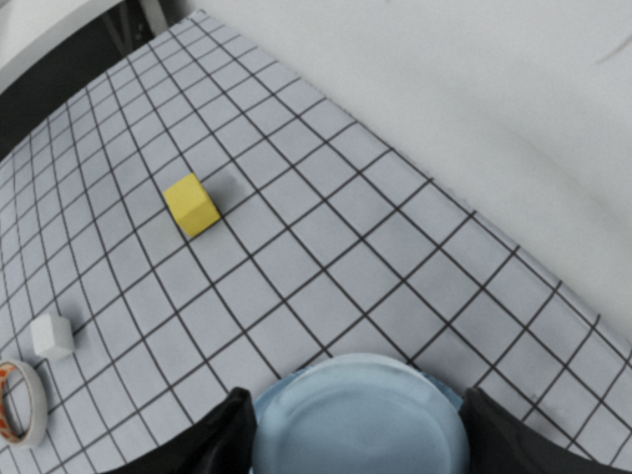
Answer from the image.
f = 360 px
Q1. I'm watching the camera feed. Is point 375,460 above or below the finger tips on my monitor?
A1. below

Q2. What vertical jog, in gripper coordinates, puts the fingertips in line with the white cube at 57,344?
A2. 71 millimeters down

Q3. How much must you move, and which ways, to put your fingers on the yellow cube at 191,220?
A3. 137 millimeters left, 30 millimeters up, 176 millimeters forward

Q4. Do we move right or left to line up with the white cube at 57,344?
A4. left

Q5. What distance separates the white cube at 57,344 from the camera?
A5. 202 millimeters

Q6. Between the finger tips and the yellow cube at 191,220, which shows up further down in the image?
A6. the finger tips

